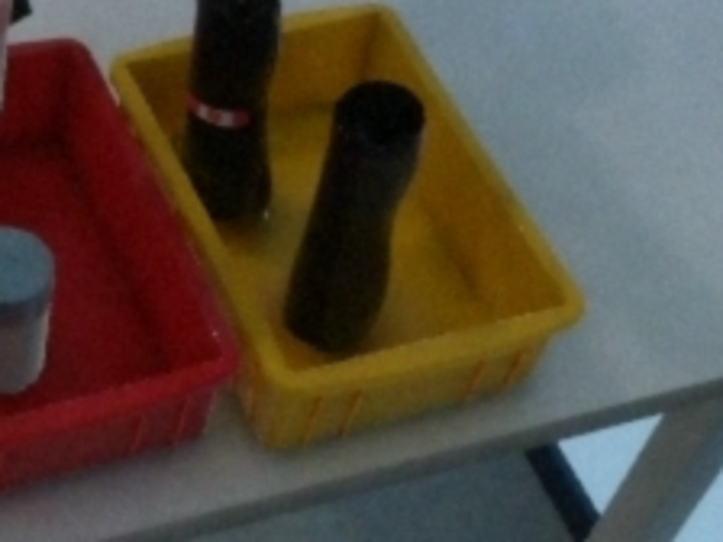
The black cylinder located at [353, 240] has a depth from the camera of 863 mm.
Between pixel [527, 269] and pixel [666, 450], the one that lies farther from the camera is pixel [666, 450].
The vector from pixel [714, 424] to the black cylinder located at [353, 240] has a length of 403 mm.
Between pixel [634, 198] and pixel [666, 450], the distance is 238 mm.
